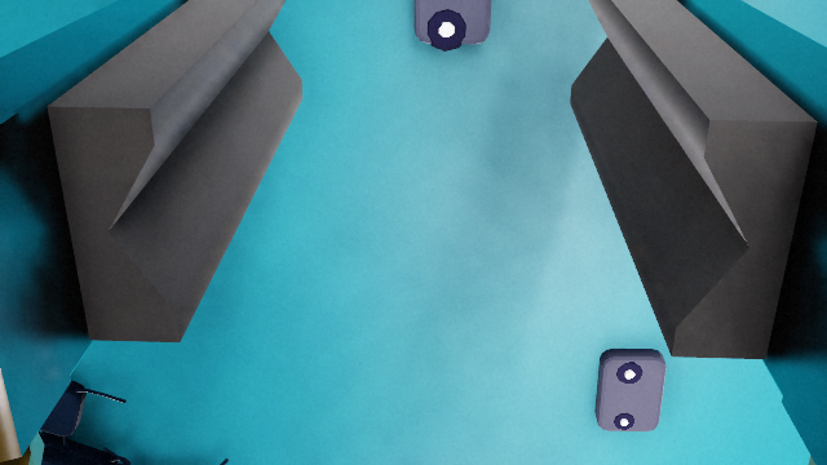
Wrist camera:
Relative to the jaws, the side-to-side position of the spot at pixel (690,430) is 6 centimetres to the right.
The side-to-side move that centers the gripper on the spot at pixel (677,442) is 5 centimetres to the right.
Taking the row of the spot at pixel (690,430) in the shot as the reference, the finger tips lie above it.
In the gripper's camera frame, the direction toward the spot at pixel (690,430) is down.
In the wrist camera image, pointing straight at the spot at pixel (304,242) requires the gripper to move down.
